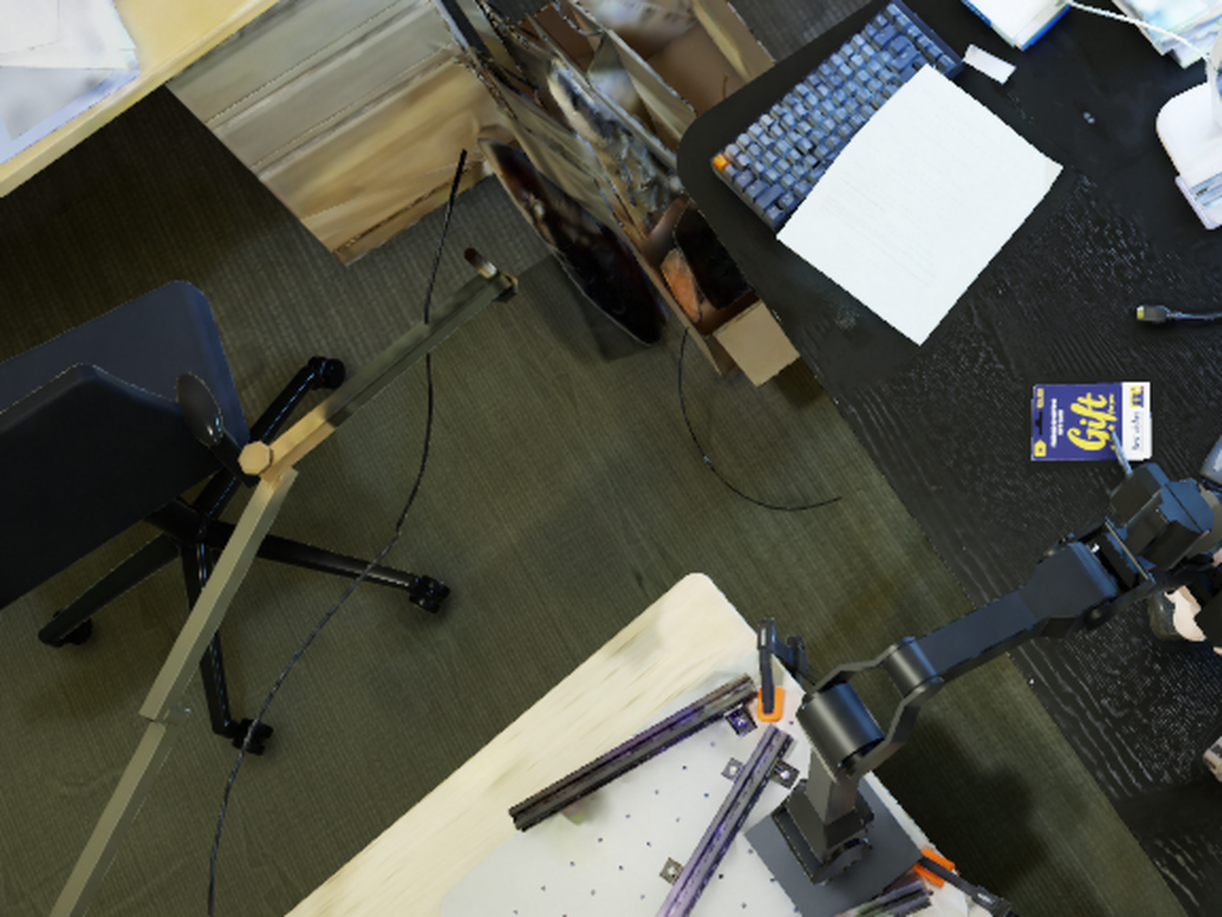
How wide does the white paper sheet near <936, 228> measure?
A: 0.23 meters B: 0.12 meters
A
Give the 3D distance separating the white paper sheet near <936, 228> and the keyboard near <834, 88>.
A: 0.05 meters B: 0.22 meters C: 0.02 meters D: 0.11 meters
B
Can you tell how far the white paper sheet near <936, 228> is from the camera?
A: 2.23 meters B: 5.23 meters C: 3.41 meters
A
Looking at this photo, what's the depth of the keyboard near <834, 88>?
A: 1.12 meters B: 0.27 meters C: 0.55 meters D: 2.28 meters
D
